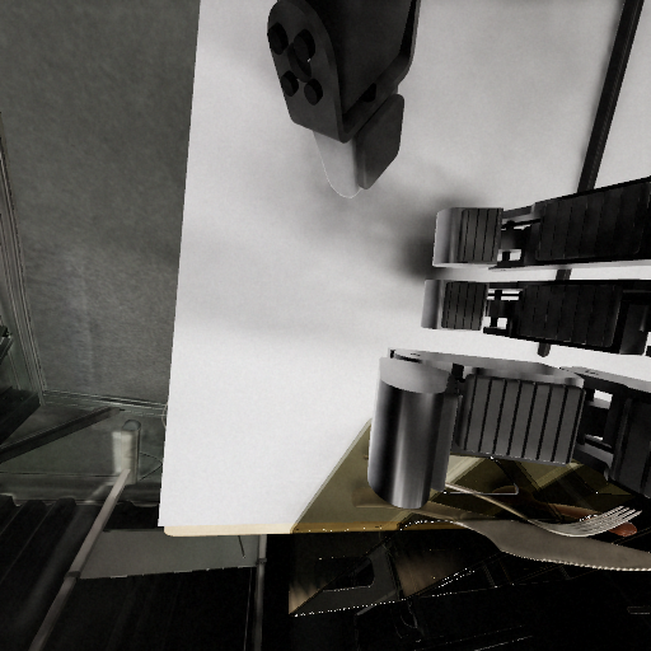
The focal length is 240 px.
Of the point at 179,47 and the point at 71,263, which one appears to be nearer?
the point at 179,47

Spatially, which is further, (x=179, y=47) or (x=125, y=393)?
(x=125, y=393)

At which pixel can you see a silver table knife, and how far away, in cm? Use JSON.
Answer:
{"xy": [544, 548], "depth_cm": 17.7}

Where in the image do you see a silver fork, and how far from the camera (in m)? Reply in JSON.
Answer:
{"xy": [586, 530], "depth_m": 0.173}

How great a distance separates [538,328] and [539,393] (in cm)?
4.6

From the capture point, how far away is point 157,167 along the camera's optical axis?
584 mm

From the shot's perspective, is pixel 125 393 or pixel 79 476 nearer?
pixel 125 393

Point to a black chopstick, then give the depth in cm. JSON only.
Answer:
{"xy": [627, 40], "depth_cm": 9.0}

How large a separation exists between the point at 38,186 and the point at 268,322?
84.4 cm

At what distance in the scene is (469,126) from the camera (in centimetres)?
10.2

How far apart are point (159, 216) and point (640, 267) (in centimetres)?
84.9

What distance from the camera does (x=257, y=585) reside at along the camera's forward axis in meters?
1.02

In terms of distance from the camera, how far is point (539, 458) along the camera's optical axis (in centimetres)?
6.3

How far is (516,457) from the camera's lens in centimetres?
6.3

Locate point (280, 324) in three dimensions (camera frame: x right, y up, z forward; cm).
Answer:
(-2.7, 0.0, 14.3)

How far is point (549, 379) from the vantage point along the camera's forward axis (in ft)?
0.21

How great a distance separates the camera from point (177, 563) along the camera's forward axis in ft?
3.30

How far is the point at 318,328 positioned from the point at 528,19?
0.493 ft

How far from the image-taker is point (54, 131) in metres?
0.52

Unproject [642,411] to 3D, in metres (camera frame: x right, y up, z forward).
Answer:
(0.072, -0.019, 0.054)
